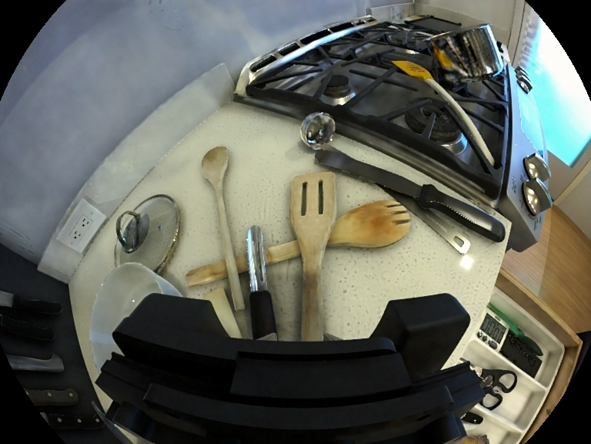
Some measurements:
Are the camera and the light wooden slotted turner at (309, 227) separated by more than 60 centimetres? nope
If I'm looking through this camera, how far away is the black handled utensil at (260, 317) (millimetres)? Estimated at 204 millimetres.
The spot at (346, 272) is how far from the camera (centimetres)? Maybe 23.2 centimetres.
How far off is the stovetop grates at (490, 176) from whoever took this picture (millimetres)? I'd say 196 millimetres.
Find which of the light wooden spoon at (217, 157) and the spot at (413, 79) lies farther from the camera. The spot at (413, 79) lies farther out.
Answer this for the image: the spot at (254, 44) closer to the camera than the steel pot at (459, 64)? nope
